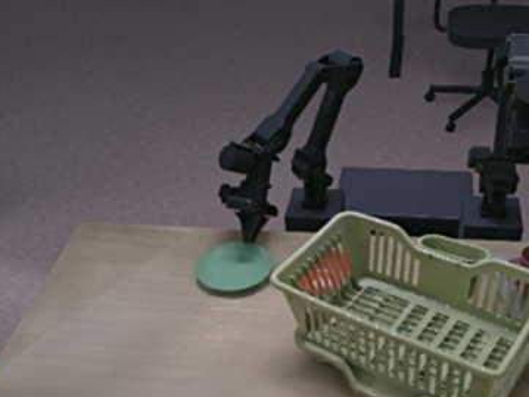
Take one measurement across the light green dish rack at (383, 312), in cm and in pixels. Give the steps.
True size ≈ 49.8 cm
Edges: (269, 276), (527, 361)
Apparent size = √((527 - 269)² + (361 - 276)²) = 272 px
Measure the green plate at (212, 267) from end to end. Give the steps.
True size ≈ 17.9 cm
Edges: (194, 266), (272, 266)
Apparent size = 272 - 194 = 78 px
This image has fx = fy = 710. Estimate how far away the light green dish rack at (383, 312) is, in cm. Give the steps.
Depth = focal length · true size / apparent size = 710 · 49.8 / 272 = 130.0 cm
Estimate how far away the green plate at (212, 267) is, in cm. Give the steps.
Depth = focal length · true size / apparent size = 710 · 17.9 / 78 = 162.9 cm
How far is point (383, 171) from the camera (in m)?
2.168
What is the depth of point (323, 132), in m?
1.703
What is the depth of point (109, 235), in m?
1.768
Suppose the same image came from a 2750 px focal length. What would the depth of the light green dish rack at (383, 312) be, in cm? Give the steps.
Depth = focal length · true size / apparent size = 2750 · 49.8 / 272 = 503.5 cm
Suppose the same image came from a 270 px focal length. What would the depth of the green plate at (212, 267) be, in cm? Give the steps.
Depth = focal length · true size / apparent size = 270 · 17.9 / 78 = 62.0 cm
